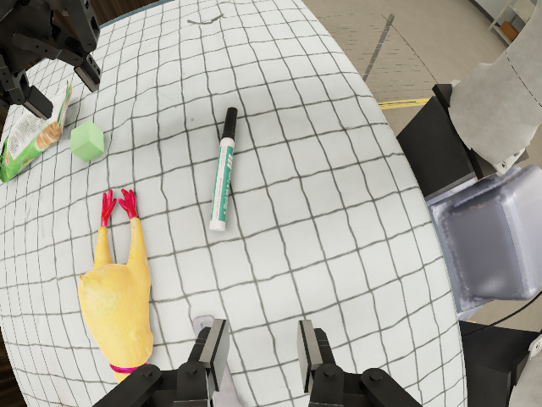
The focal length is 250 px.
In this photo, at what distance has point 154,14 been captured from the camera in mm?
360

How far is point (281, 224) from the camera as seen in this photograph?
0.845ft

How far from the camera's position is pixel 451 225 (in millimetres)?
389

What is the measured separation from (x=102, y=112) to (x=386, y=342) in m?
0.490

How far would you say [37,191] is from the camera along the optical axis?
10.25 inches

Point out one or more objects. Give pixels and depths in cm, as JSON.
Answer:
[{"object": "marker", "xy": [223, 185], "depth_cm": 25.1}, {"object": "yellow rubber chicken", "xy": [121, 318], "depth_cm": 18.1}, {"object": "green cube", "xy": [90, 140], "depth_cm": 24.2}]

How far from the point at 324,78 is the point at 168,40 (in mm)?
277

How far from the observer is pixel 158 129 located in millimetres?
287

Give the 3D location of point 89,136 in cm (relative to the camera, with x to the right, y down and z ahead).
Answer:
(-22.8, -8.5, 24.2)

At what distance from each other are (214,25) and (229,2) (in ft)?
0.270

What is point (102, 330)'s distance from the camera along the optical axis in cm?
16.8

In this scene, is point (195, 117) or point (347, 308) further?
point (195, 117)

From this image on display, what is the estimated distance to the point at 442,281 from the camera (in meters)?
0.243

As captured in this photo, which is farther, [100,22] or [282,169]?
[100,22]

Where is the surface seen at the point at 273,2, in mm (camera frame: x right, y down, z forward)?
(6, -389, 367)

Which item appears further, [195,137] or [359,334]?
[195,137]

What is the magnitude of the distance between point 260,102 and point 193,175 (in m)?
0.127

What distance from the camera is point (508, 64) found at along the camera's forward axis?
16.9 cm
